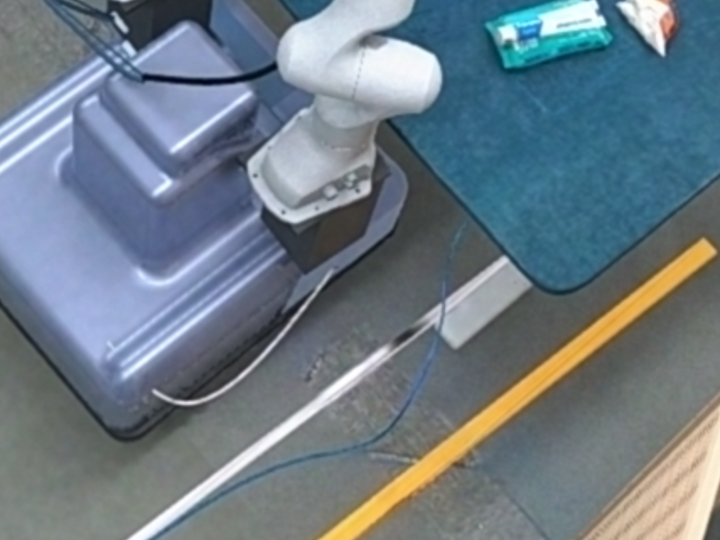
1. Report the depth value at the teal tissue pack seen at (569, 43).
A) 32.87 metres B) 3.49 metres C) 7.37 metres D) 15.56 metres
B
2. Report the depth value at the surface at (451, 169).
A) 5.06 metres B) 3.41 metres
B
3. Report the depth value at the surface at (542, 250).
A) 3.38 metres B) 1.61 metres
A
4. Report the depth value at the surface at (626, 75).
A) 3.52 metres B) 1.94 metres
A
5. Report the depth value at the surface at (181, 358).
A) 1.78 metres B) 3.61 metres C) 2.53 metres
B
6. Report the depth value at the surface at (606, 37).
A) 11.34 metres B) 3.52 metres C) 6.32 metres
B
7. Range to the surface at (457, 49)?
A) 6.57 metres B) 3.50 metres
B
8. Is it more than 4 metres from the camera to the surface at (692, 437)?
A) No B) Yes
A
